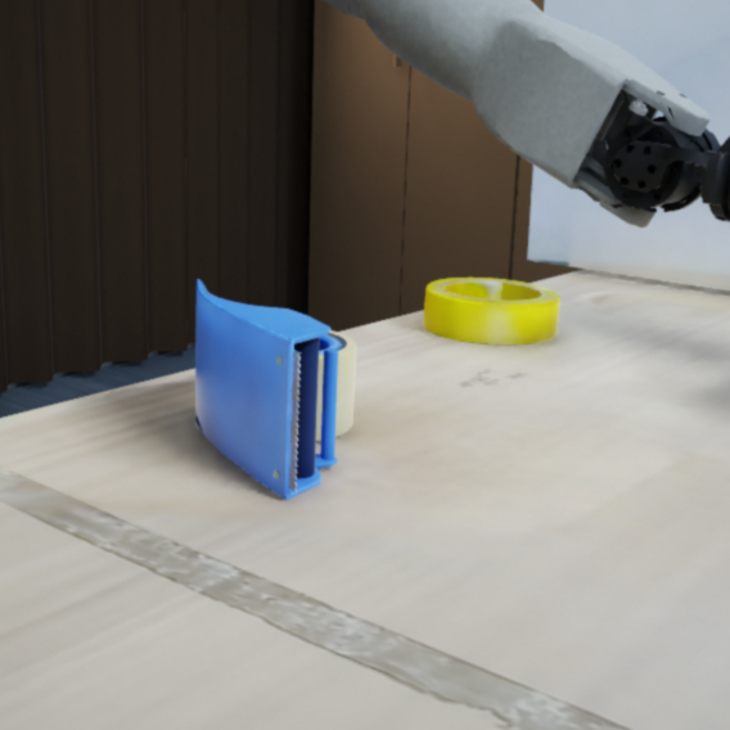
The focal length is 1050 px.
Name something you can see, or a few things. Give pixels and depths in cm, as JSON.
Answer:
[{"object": "yellow tape roll", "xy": [486, 320], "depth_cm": 78.3}, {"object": "blue tape dispenser", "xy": [301, 396], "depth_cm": 48.7}]

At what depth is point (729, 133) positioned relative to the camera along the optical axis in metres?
0.99

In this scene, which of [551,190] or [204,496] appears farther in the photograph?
[551,190]

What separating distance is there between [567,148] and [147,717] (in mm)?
580

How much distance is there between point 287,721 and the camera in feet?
1.03

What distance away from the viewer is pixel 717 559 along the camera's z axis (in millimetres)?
436

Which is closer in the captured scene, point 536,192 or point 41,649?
point 41,649

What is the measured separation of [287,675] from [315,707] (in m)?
0.02

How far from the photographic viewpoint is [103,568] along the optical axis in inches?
16.05

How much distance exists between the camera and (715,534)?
0.46 meters

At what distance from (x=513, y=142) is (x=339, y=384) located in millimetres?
338

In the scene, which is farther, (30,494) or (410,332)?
(410,332)

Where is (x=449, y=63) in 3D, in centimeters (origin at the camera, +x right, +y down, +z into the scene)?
(6.8, -24.5, 84.9)

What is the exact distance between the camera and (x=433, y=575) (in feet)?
1.35

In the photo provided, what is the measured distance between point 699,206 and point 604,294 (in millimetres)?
130

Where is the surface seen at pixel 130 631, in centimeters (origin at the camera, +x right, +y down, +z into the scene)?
(-8.1, 9.2, 36.2)

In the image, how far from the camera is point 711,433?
0.60 meters

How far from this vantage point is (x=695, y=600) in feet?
1.31
